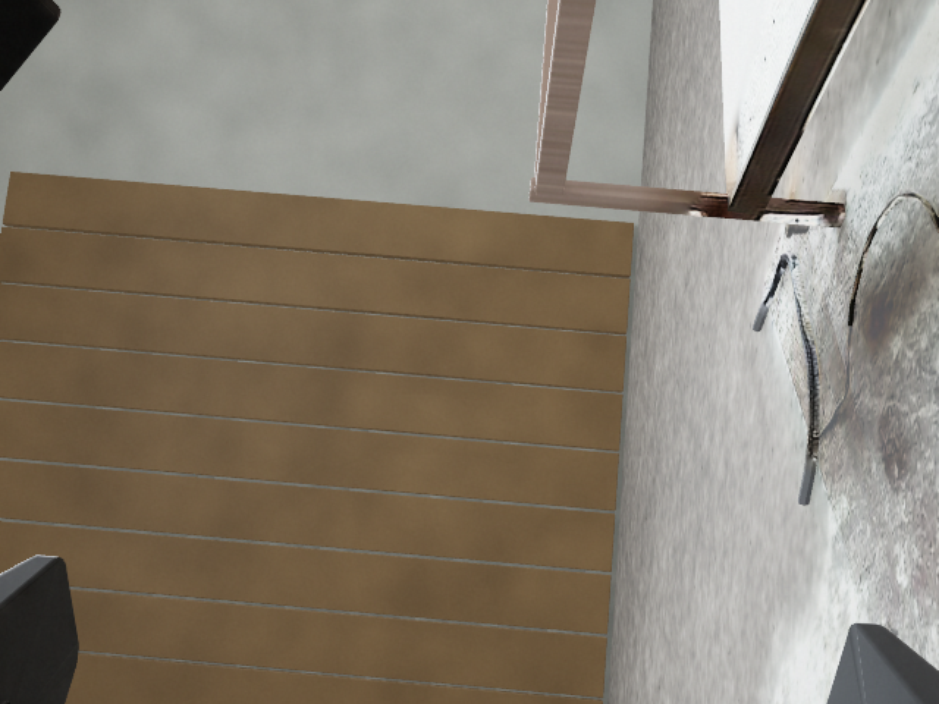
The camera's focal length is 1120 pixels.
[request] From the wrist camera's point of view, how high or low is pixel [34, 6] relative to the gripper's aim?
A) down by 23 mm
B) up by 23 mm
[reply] B) up by 23 mm
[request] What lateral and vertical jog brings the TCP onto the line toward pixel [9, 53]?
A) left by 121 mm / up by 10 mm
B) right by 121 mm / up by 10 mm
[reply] A) left by 121 mm / up by 10 mm
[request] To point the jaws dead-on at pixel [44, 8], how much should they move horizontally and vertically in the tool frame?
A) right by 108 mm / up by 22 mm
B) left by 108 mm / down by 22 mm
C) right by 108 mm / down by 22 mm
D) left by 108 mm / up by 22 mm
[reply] D) left by 108 mm / up by 22 mm
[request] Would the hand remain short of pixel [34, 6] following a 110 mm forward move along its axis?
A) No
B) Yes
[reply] B) Yes
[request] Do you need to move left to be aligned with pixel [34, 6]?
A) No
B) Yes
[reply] B) Yes
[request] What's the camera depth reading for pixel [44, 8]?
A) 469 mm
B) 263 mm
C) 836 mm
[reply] B) 263 mm
